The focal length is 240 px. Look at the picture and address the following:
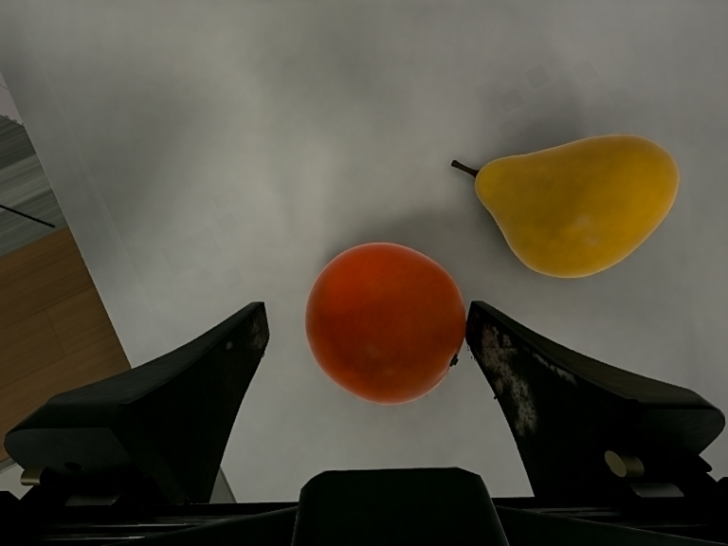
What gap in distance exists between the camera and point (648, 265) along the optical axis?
169mm

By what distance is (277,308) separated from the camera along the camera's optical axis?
0.161 metres

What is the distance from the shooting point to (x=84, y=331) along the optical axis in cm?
86.8

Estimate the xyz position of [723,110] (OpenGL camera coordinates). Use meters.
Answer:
(0.265, 0.120, -0.179)

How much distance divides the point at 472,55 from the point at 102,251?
0.291m

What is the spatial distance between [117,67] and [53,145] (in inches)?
2.70

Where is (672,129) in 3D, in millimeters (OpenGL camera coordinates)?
(225, 105, -177)

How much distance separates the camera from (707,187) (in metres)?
0.175

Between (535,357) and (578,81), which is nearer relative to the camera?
(535,357)

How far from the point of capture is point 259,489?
0.153m

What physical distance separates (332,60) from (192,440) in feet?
0.746

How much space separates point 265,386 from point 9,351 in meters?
1.390

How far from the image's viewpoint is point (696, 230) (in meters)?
0.172

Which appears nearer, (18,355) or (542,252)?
(542,252)

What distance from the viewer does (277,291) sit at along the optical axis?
0.531 feet

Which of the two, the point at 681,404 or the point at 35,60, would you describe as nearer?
the point at 681,404

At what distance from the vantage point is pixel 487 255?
16.7cm
